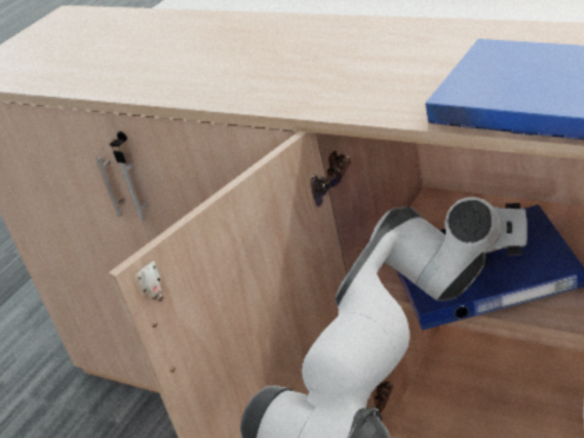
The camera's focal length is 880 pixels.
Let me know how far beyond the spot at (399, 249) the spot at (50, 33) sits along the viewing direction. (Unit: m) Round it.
0.6 metres

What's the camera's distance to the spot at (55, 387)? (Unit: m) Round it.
2.4 metres

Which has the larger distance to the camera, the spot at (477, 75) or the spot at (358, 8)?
The spot at (358, 8)

